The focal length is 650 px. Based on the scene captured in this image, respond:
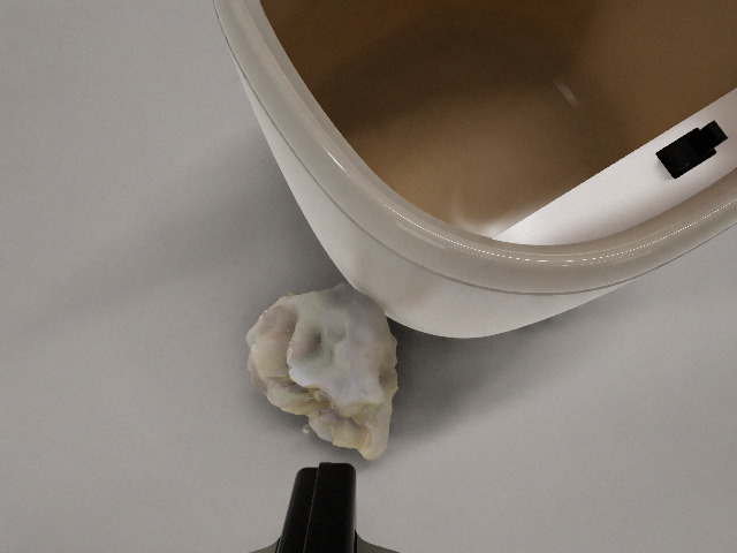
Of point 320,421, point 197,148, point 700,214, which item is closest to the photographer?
point 700,214

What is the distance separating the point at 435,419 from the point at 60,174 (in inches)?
7.18

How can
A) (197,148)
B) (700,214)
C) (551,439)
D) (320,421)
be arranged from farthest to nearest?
1. (197,148)
2. (551,439)
3. (320,421)
4. (700,214)

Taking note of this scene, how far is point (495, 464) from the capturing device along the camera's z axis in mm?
247

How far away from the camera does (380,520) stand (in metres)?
0.244

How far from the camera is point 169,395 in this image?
9.95 inches

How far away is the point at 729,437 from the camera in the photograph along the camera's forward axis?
9.80 inches

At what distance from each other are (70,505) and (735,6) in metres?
0.274

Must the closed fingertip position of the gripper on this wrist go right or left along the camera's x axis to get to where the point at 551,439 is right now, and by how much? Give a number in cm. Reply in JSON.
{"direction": "right", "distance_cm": 7.7}

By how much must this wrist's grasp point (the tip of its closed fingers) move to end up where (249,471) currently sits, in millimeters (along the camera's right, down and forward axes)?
(-37, 28, 124)

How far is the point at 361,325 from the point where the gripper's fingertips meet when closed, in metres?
0.092

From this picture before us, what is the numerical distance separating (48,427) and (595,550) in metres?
0.211

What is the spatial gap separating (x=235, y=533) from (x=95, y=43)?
0.211 metres

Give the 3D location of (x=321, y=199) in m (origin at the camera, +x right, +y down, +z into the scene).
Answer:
(-0.010, -0.017, 0.143)

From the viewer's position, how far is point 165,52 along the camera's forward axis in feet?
0.921

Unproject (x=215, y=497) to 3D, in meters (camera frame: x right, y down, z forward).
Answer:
(-0.057, 0.083, 0.245)

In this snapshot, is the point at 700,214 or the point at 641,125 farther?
the point at 641,125

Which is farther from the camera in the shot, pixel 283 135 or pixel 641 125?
pixel 641 125

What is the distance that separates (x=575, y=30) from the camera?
0.823ft

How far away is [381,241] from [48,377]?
0.183 meters

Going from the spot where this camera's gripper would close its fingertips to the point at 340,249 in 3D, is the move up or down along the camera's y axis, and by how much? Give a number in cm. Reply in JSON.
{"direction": "up", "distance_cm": 5.3}

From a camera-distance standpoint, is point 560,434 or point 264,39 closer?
point 264,39

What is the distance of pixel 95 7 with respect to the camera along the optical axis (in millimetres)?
285

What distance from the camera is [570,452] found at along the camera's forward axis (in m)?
0.248

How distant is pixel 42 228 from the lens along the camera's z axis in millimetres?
266

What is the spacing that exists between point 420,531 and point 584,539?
0.060m

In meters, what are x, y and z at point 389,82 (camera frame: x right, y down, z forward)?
(0.009, -0.081, 0.274)
